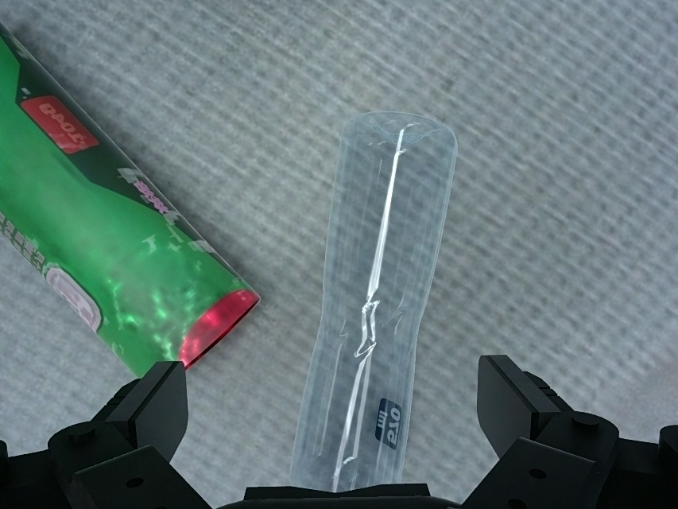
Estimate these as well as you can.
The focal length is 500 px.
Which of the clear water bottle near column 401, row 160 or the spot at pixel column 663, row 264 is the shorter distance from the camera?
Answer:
the clear water bottle near column 401, row 160
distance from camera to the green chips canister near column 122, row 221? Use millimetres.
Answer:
~213 millimetres
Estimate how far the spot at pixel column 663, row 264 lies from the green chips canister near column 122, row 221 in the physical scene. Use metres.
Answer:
~0.294 metres
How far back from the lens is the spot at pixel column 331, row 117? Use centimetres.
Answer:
~27.9 centimetres
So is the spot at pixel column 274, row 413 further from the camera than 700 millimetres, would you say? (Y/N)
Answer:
N
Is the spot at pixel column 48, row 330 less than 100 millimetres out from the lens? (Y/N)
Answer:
N
